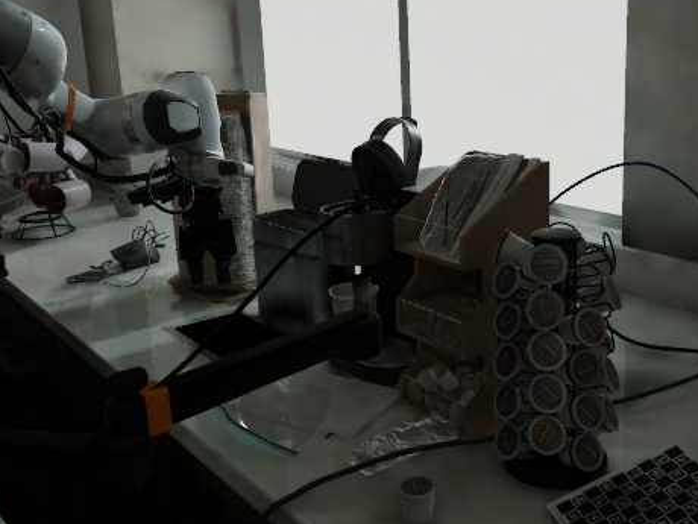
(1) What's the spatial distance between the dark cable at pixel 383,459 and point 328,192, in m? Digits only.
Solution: 0.75
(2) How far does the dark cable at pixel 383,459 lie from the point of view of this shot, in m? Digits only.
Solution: 1.17
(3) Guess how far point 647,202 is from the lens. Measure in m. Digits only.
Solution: 1.80
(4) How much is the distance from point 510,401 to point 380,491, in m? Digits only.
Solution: 0.21
